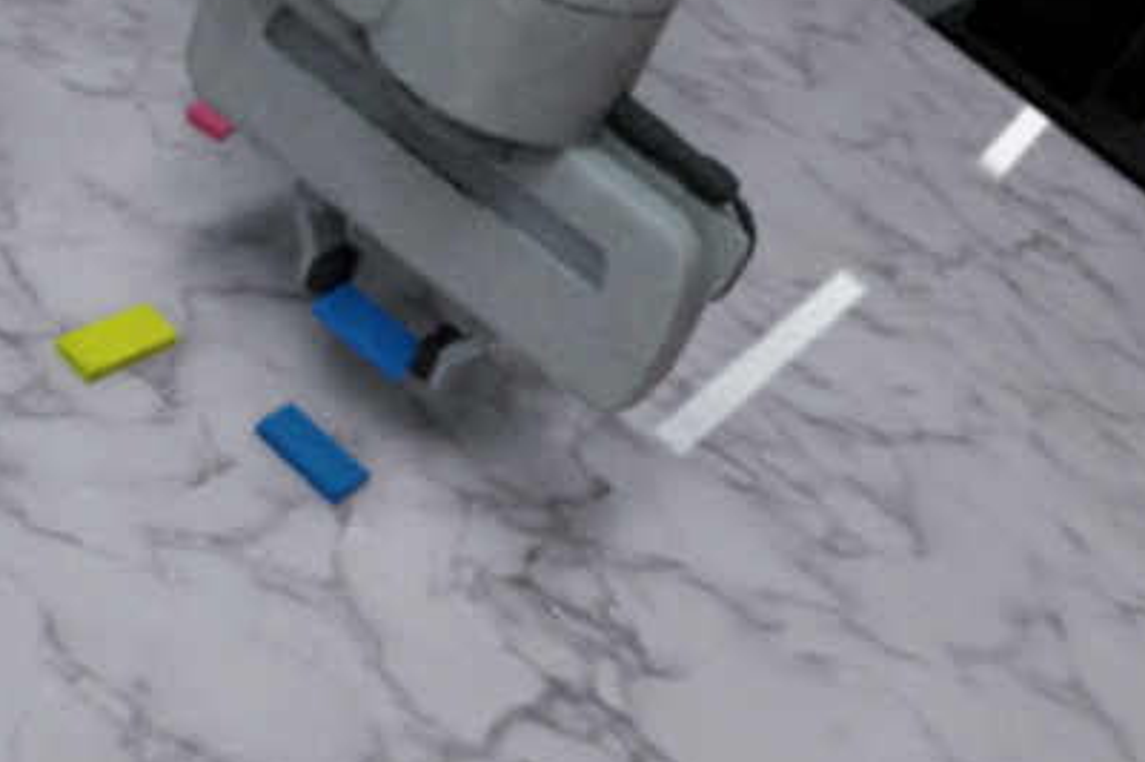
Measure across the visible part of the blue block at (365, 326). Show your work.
Physical span ≈ 4.0 cm
Edges: (326, 295), (408, 361)
Span in the image = sqrt((408 - 326)^2 + (361 - 295)^2) = 105 px
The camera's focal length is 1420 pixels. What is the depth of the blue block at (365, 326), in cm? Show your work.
Distance from the camera = focal length * physical span / span in the image = 1420 * 4.0 / 105 = 54.1 cm
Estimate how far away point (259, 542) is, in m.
0.507
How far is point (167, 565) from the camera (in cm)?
48.6
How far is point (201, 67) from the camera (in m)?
0.492
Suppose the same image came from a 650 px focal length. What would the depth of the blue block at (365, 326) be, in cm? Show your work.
Distance from the camera = focal length * physical span / span in the image = 650 * 4.0 / 105 = 24.8 cm
